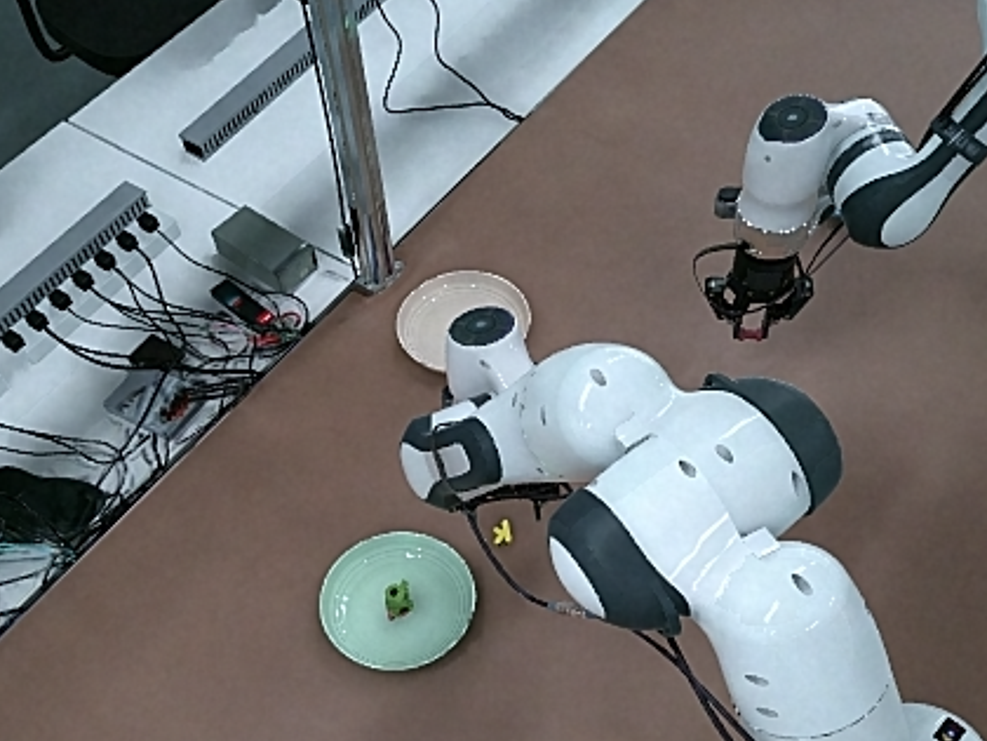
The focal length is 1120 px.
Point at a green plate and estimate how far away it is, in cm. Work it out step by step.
Pixel: (377, 558)
Opposite edges: (319, 601), (474, 601)
Apparent span = 474 - 319 = 155 px
Actual span ≈ 19.8 cm
Depth = focal length · actual span / apparent span = 1120 · 19.8 / 155 = 143.1 cm
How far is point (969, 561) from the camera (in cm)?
140.6
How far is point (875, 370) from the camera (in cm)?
157.7
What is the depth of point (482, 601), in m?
1.442
